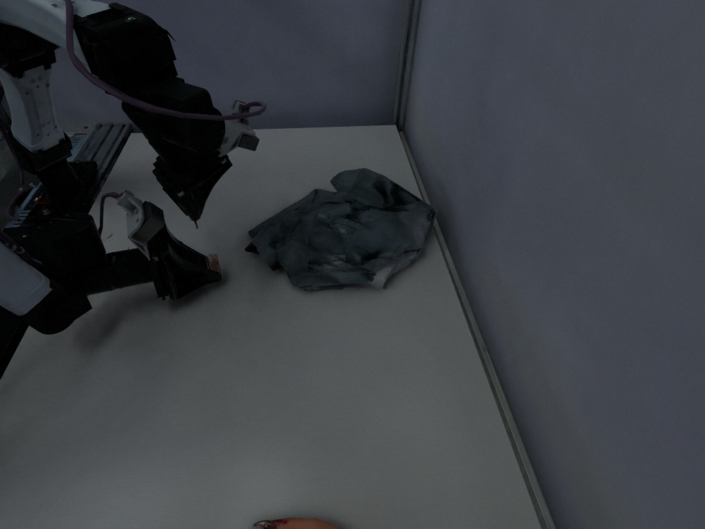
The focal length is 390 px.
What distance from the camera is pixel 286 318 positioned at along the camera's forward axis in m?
0.652

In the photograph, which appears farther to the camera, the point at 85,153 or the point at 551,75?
the point at 85,153

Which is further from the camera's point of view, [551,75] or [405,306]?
[405,306]

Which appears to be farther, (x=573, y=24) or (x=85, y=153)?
(x=85, y=153)

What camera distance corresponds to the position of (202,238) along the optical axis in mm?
773

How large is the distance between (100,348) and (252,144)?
0.390 m

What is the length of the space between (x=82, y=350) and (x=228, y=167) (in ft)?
1.176

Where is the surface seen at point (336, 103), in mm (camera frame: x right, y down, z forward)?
(-45, -452, 1101)

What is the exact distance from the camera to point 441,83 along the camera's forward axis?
80.9 cm

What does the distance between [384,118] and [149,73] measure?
0.787m

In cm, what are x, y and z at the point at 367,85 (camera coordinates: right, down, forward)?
(4.2, -48.9, 107.4)

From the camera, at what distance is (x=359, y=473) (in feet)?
1.629

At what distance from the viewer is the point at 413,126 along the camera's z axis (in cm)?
104.5

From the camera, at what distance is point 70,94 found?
3.316ft

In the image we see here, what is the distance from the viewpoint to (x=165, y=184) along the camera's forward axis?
55.8cm

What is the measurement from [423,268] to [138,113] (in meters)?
0.510

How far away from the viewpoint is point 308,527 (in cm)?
43.5
